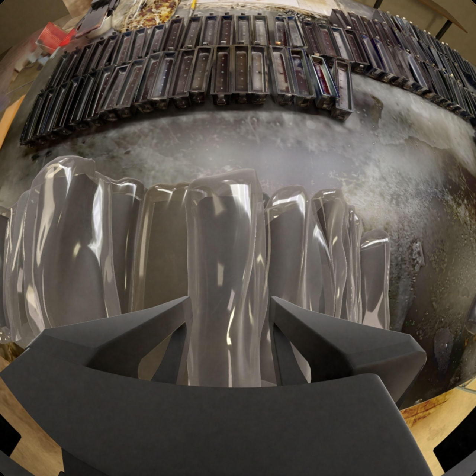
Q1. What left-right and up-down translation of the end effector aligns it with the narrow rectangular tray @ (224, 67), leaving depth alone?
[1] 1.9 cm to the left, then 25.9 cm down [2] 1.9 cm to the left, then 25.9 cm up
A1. [2]

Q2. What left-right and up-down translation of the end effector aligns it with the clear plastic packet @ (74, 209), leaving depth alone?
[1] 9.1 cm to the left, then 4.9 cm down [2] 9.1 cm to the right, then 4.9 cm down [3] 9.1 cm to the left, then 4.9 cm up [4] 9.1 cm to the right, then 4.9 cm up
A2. [3]

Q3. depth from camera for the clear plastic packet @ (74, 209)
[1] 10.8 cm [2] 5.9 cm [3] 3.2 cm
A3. [1]

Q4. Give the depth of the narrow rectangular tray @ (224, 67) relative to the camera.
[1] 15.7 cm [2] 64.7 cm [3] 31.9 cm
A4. [3]

